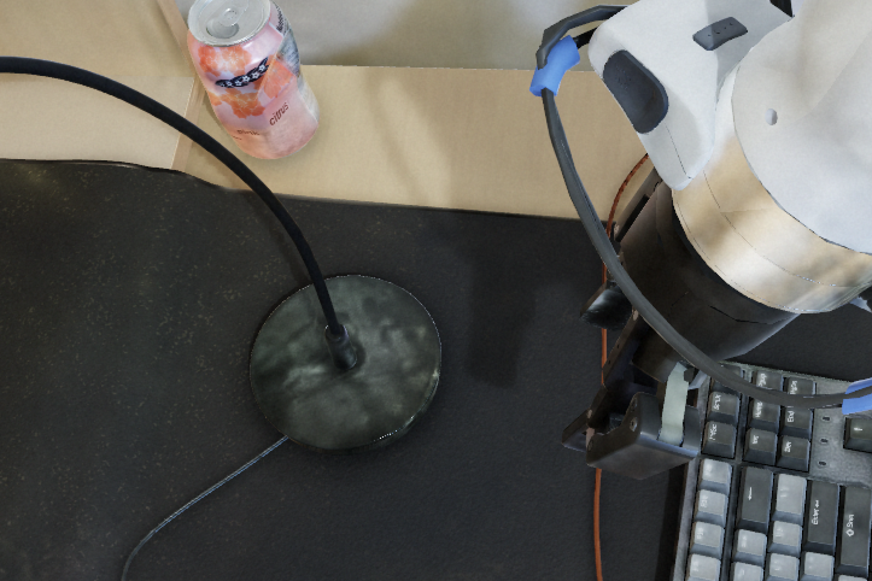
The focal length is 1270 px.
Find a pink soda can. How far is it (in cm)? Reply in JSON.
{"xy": [251, 80], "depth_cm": 81.4}
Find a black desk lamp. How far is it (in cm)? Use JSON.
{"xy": [319, 370], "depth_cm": 79.4}
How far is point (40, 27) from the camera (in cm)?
88.0
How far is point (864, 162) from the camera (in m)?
0.37
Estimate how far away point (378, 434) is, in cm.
77.1
